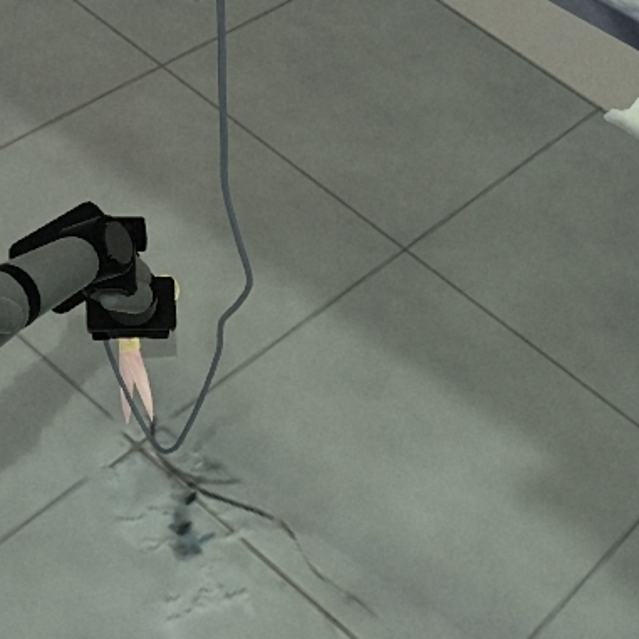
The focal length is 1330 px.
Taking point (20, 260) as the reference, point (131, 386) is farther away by 0.3m.
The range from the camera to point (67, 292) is 1.3m.
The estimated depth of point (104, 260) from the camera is 1.4m.
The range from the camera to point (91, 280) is 1.4m.
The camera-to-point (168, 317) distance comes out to 1.6m.
